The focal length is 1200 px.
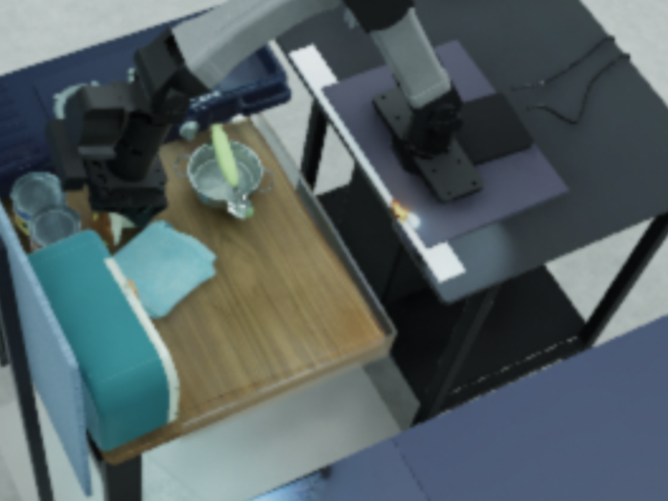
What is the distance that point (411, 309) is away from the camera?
2.171 meters

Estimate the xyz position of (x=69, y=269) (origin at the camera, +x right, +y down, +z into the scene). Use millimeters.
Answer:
(-303, 22, 1361)

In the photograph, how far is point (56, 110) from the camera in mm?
1611

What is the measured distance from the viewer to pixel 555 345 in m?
2.180

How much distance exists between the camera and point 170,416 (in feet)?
4.592

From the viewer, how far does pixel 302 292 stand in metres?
1.571

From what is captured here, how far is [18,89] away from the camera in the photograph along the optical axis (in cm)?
163.4

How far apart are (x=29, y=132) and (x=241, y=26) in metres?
0.422

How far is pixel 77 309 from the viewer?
1331mm

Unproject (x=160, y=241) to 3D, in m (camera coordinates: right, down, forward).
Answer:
(-0.229, -0.011, 1.575)

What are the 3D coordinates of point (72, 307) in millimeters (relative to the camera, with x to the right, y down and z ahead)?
(-295, 64, 1333)

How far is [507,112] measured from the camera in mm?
1763

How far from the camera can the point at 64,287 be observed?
1.347m
